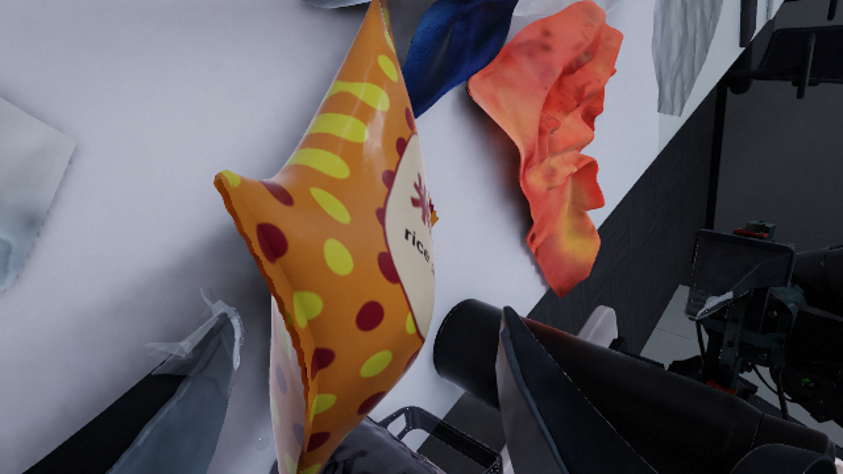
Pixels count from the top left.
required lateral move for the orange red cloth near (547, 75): right
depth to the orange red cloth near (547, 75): 29 cm
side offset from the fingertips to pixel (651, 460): 13 cm right
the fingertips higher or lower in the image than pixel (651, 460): higher
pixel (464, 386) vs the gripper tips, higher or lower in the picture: lower
